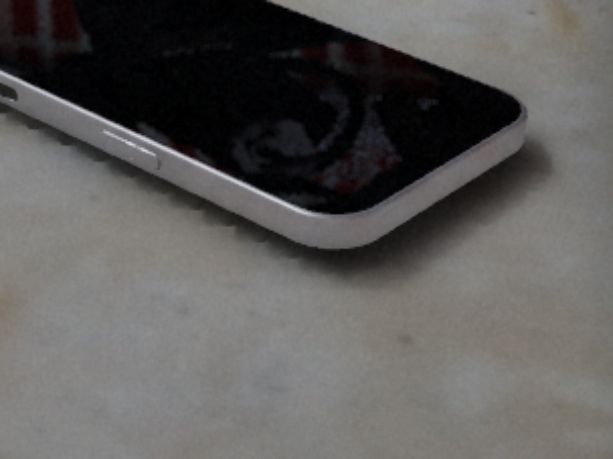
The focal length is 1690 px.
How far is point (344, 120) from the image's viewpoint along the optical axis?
351mm

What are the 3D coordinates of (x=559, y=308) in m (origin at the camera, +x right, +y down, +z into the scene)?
(0.048, 0.015, 0.316)

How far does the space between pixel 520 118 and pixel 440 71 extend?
2.6 centimetres

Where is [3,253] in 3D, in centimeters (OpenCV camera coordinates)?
(-5.8, 0.5, 32.2)

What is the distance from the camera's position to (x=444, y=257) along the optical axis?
1.078ft

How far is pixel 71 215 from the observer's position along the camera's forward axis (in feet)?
1.099

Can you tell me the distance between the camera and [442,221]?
34.0cm

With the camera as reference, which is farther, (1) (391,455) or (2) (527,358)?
(2) (527,358)

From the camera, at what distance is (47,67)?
0.366 meters

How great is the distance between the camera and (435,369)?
29.8 cm

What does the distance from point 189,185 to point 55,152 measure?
0.036 metres

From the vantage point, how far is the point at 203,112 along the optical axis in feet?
1.153

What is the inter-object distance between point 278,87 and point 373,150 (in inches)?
1.30

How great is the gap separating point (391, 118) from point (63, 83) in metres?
0.070

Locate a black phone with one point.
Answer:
(251, 98)

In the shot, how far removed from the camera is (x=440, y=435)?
0.283m
